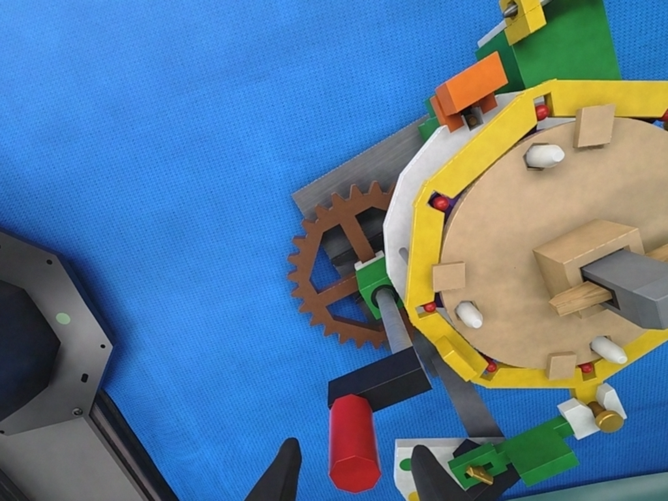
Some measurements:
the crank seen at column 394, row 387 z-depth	11.6 centimetres
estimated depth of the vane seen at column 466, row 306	13.3 centimetres
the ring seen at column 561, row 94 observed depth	11.0 centimetres
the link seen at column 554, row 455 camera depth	14.5 centimetres
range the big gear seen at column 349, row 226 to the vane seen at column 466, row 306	10.3 centimetres
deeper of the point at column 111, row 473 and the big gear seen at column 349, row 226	The point at column 111, row 473
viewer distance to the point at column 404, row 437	31.0 centimetres
